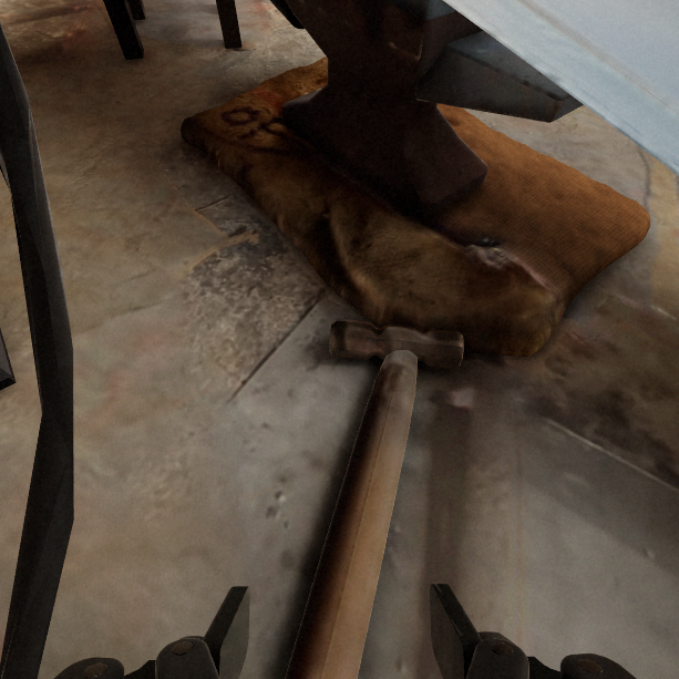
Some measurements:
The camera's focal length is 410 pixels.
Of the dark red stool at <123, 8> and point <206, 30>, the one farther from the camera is point <206, 30>.
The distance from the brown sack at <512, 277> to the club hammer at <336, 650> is 29 cm.
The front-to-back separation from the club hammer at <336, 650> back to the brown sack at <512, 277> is 14 cm.
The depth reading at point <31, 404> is 32 cm.
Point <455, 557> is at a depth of 26 cm.
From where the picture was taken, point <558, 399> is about 32 cm away.
